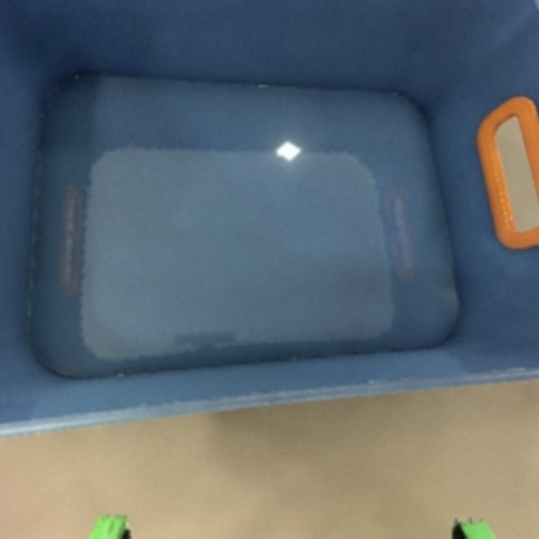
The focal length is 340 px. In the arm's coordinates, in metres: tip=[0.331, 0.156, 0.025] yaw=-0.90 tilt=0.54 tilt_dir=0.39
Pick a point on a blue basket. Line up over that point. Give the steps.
Blue basket: at (304, 184)
Spot straight below the gripper: (250, 425)
Gap right in the image: about 0.033 m
Gap up in the image: about 0.148 m
Image right, in the arm's axes = (cos(yaw), sin(yaw)) = (cos(-0.90), sin(-0.90)) = (0.622, -0.783)
Image up, in the arm's axes = (-sin(yaw), cos(yaw)) = (0.783, 0.622)
Move = gap right * image right + gap up * image up = 0.033 * (0.622, -0.783) + 0.148 * (0.783, 0.622) = (0.136, 0.066) m
New position = tip + move = (0.331, 0.156) + (0.136, 0.066) = (0.467, 0.222) m
Distance to move = sqrt(0.136^2 + 0.066^2) = 0.151 m
Lined up already (within 0.02 m)? 0.151 >= 0.02, so no
